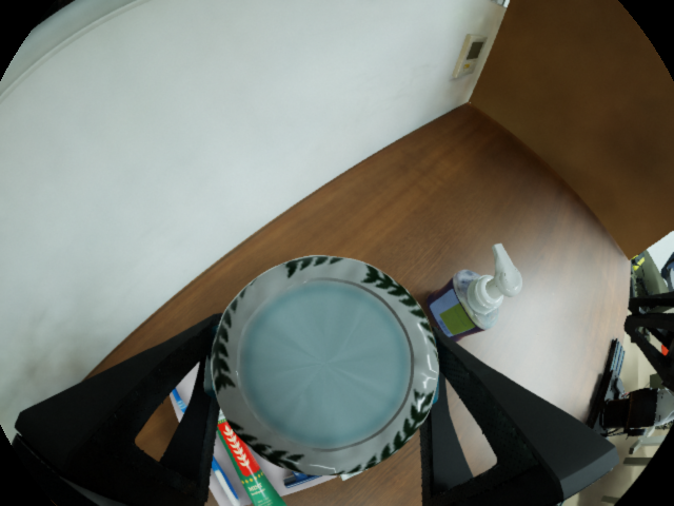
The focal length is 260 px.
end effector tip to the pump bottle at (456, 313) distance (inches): 10.4
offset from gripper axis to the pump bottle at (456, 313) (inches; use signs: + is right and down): 6.1, 5.5
